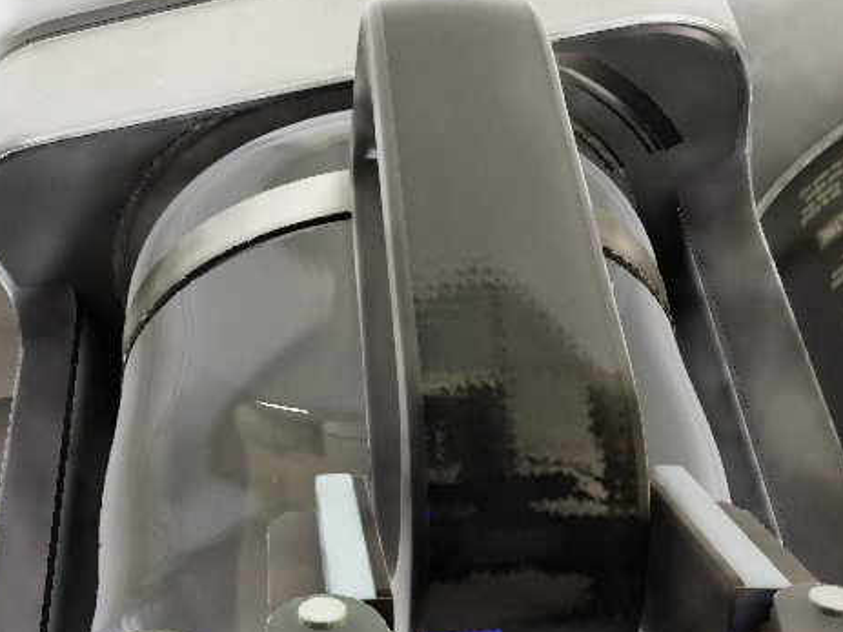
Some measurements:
**What's the approach-axis offset to the spot at (x=159, y=35) from the fingertips? (Unit: inches) Roughly is fine.**
6 in.

**Which way should you move, and how far in each direction, so you point directly at the spot at (x=457, y=93)? (Unit: inches) Roughly is fine.**
Left by 0 in, then up by 2 in.

**Advance the TCP 2.4 in along its approach direction: would it remain short of the spot at (x=457, y=93)?**
No.

